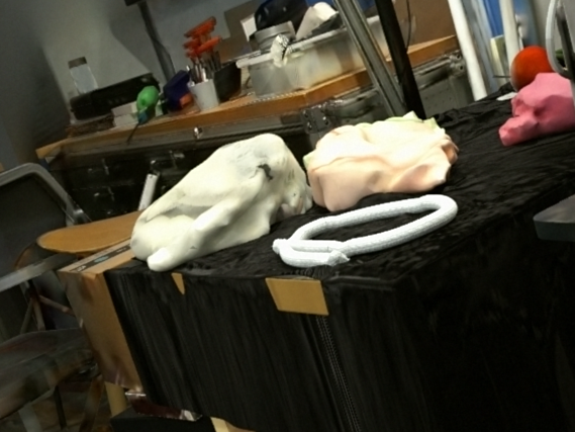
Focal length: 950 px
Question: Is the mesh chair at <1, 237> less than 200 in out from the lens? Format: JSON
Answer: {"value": true}

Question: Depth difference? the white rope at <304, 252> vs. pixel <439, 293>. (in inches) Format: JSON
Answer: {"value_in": 5.8}

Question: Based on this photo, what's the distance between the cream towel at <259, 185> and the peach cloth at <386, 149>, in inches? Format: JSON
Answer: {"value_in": 6.5}

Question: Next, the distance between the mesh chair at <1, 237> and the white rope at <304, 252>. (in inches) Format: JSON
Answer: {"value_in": 65.7}

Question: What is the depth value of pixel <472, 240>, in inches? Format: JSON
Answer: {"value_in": 34.4}

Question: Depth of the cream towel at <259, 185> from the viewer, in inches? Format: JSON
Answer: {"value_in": 46.2}

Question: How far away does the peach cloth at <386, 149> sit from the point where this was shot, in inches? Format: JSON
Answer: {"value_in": 46.4}

